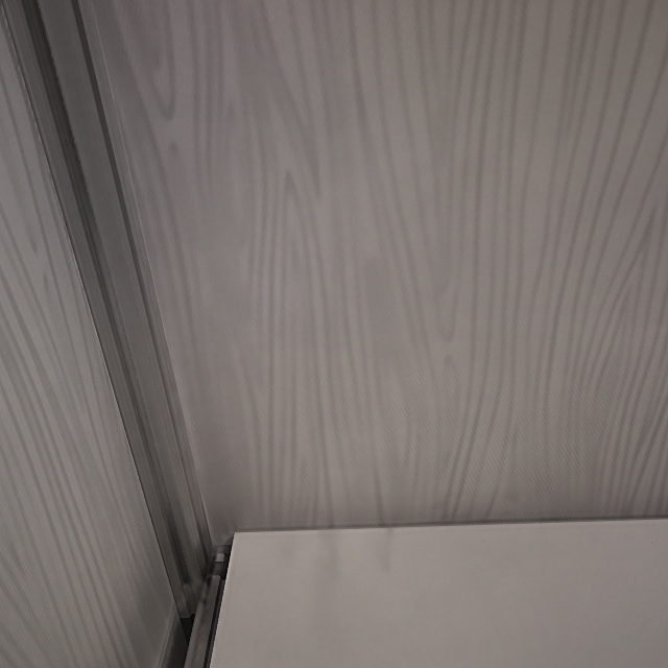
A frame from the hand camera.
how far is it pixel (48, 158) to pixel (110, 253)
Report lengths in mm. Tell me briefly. From pixel (48, 158) to pixel (110, 253) it is 62 millimeters.
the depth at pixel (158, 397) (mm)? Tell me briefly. The depth of pixel (158, 397) is 442 millimeters.
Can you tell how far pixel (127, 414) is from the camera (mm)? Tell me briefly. Pixel (127, 414) has a depth from the camera of 450 millimeters.
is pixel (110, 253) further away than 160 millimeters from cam yes
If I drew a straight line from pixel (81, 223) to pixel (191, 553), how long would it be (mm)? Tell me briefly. The distance of pixel (81, 223) from pixel (191, 553) is about 285 millimeters.
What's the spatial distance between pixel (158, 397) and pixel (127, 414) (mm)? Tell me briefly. The Euclidean distance from pixel (158, 397) to pixel (127, 414) measures 28 millimeters.
